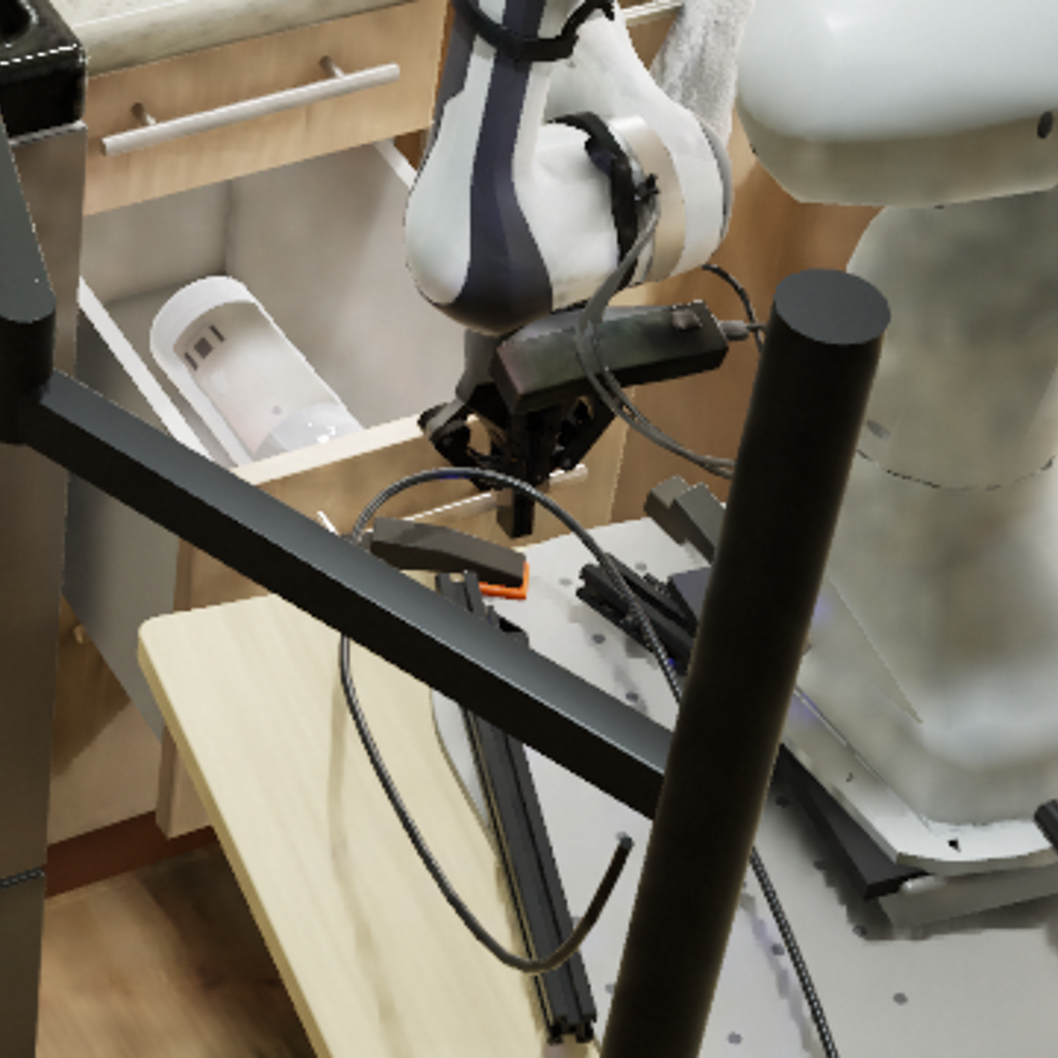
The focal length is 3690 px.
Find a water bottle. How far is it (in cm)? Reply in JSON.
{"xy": [265, 398], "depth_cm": 248.4}
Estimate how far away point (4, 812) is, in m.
2.46
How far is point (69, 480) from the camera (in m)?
2.38
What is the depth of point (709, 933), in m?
1.26
